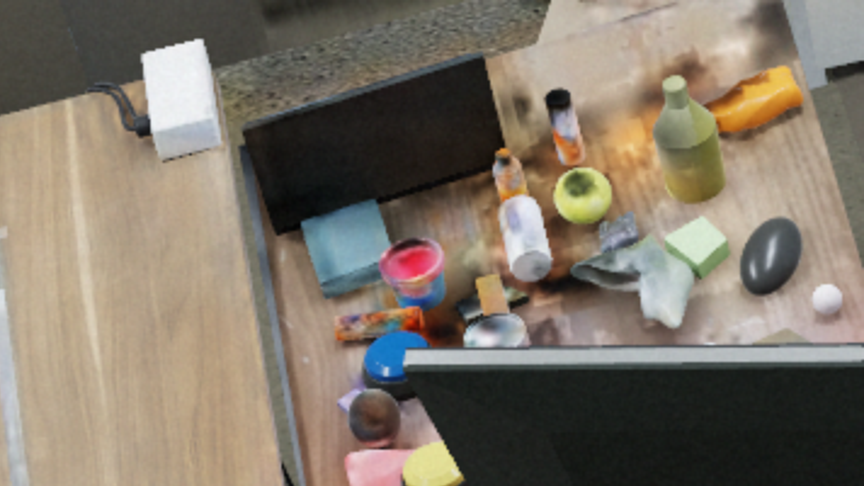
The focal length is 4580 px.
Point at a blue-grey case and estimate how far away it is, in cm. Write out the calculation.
Location: (348, 234)
Edge pixels: (313, 260), (388, 236)
Apparent span = sqrt((388 - 313)^2 + (260 - 236)^2) = 79 px
True span: about 8.4 cm
Distance = focal length * true span / apparent span = 4580 * 8.4 / 79 = 487.0 cm
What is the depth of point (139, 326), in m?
4.884
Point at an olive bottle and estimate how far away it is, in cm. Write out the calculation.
Location: (695, 156)
Edge pixels: (655, 147), (718, 131)
Apparent span = sqrt((718 - 655)^2 + (147 - 131)^2) = 65 px
True span: about 6.8 cm
Distance = focal length * true span / apparent span = 4580 * 6.8 / 65 = 479.1 cm
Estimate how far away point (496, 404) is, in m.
4.112
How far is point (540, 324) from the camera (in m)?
4.799
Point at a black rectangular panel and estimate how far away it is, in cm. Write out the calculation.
Location: (450, 117)
Edge pixels: (257, 180), (495, 106)
Apparent span = sqrt((495 - 257)^2 + (180 - 106)^2) = 249 px
True span: about 26.6 cm
Distance = focal length * true span / apparent span = 4580 * 26.6 / 249 = 489.3 cm
